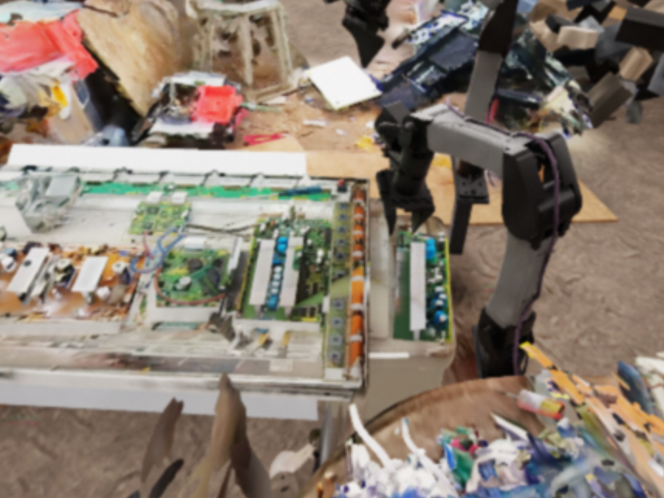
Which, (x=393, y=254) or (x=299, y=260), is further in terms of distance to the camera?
(x=393, y=254)

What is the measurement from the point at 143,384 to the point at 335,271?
0.43 metres

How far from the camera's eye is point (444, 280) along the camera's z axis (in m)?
1.22

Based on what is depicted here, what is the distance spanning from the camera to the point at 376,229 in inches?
52.07

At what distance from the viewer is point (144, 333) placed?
1.09 m

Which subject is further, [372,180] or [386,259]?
[372,180]

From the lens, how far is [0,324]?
3.567ft

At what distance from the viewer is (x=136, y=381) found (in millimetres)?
997

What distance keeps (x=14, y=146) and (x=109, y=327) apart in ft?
2.41

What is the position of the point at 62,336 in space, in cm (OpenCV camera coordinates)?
(-51.7, 16.8, 108.8)

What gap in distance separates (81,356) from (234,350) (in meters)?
0.28

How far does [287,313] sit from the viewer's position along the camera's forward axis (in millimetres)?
1091

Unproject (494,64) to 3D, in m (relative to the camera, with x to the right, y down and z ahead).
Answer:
(0.349, -0.396, 1.241)

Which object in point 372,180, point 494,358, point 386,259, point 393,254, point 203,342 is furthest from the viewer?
point 372,180

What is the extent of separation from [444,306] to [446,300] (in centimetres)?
1.7

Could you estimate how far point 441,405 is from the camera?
79.7 cm

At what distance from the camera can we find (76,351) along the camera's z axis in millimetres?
1062
